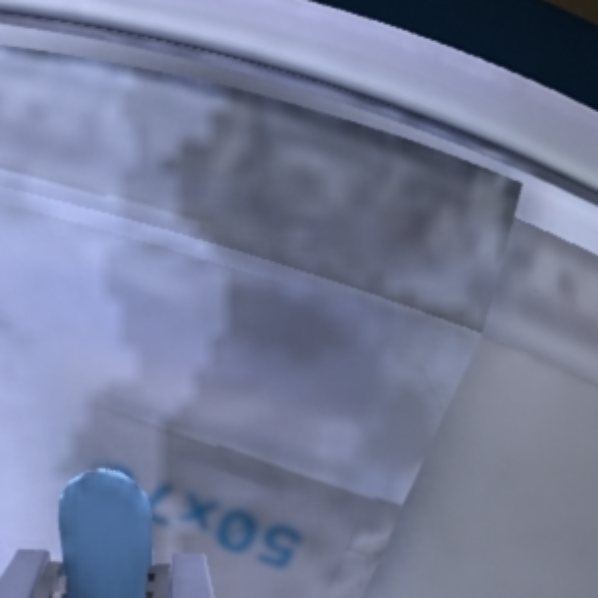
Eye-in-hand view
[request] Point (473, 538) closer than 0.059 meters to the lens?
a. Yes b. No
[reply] b. No
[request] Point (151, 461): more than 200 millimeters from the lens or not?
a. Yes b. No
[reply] b. No
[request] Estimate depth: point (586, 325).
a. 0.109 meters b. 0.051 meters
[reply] a. 0.109 meters
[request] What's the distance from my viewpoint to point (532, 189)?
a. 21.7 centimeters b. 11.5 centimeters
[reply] b. 11.5 centimeters
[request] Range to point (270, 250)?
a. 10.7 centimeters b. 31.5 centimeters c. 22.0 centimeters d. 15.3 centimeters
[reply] a. 10.7 centimeters
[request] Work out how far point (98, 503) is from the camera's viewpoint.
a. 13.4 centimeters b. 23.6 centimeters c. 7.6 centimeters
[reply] c. 7.6 centimeters
